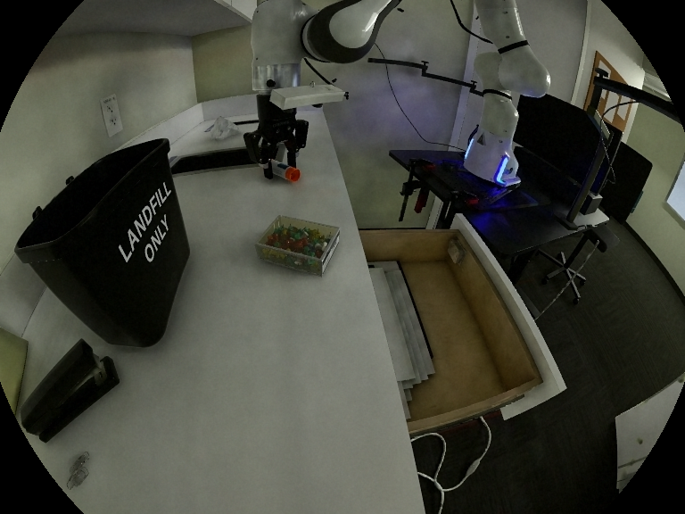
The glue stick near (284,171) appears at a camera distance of 18.2 inches.
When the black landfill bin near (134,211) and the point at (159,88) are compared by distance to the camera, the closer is the black landfill bin near (134,211).
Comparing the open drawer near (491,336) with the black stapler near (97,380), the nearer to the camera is the black stapler.
